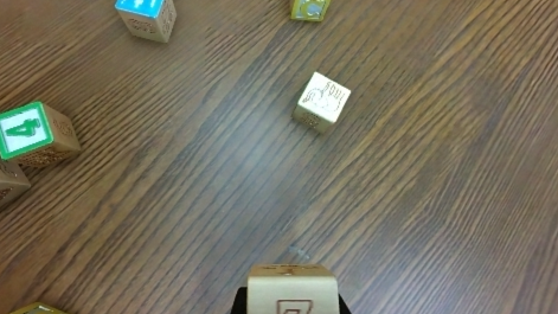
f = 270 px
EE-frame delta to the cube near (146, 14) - left by 9.6 cm / up by 9.8 cm / forward by 14.8 cm
